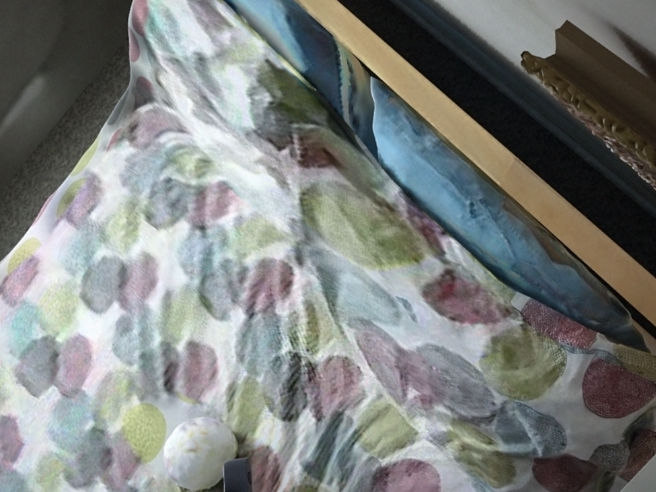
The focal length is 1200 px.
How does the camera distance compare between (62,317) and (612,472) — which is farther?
(62,317)

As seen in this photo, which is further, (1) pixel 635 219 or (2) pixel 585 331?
(1) pixel 635 219

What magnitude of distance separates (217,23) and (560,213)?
904mm

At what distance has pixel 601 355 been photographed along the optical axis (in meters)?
1.841

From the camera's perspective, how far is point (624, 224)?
2.610 meters

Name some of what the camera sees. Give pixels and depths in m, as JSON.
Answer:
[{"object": "white ball", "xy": [189, 468], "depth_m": 2.366}]

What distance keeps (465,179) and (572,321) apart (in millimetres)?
313

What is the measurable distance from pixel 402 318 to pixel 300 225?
37.5 cm

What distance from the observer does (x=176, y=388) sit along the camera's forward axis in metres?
2.582

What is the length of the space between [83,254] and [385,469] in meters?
0.992

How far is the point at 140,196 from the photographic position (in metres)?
2.812

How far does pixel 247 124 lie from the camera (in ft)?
7.904

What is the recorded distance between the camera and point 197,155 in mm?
2679

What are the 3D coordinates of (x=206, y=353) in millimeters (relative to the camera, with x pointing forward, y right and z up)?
(2576, -262, -230)

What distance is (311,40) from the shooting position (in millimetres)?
2312

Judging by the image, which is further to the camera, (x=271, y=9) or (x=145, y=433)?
(x=145, y=433)

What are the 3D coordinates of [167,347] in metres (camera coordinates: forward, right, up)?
(2.637, -0.354, -0.224)

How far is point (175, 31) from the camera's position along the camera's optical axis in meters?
2.506
